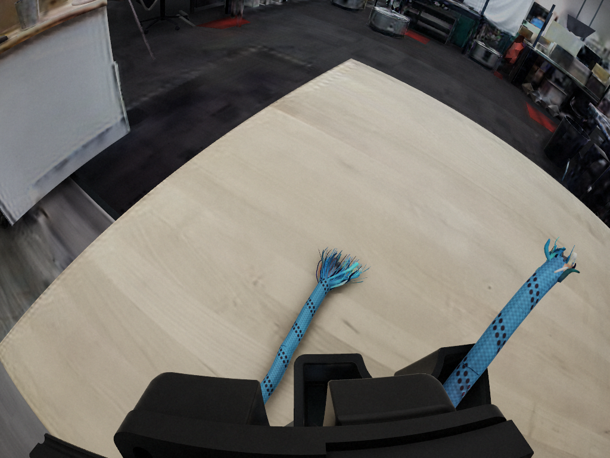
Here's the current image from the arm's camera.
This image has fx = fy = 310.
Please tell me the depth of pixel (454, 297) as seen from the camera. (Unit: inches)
12 inches
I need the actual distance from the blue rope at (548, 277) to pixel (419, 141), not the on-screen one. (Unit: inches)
16 inches
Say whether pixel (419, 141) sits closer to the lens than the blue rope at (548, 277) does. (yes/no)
No
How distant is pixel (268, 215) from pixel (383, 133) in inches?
10 inches
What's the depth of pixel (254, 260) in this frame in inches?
11 inches
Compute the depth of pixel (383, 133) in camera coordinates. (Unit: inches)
18 inches
